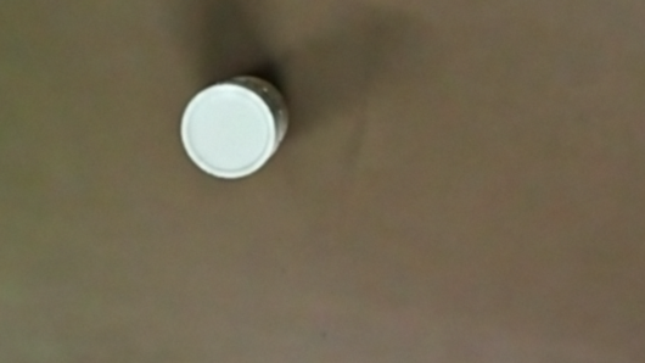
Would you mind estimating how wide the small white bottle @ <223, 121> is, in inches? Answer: About 1.3 inches.
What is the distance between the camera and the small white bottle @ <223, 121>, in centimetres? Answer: About 18.9 centimetres.
